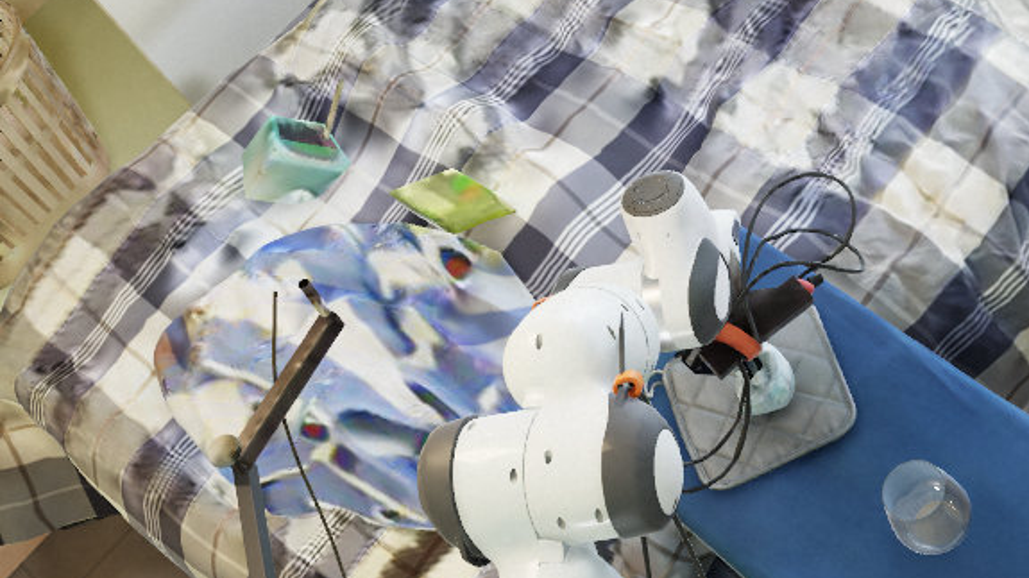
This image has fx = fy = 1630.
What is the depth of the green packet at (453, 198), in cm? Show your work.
Physical size ≈ 8.9 cm
Edges: (437, 227), (467, 177)
Size in pixels = √((467 - 437)² + (227 - 177)²) = 58 px
Distance from the camera = focal length × physical size / size in pixels = 1630 × 8.9 / 58 = 250.1 cm
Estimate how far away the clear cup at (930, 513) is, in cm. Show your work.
Physical size ≈ 10.8 cm
Edges: (889, 472), (958, 541)
Size in pixels = √((958 - 889)² + (541 - 472)²) = 98 px
Distance from the camera = focal length × physical size / size in pixels = 1630 × 10.8 / 98 = 179.6 cm
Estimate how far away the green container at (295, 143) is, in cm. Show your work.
Physical size ≈ 14.8 cm
Edges: (247, 147), (334, 141)
Size in pixels = √((334 - 247)² + (147 - 141)²) = 87 px
Distance from the camera = focal length × physical size / size in pixels = 1630 × 14.8 / 87 = 277.3 cm
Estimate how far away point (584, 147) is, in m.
2.500
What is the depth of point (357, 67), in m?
2.688
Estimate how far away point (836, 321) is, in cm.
201.3
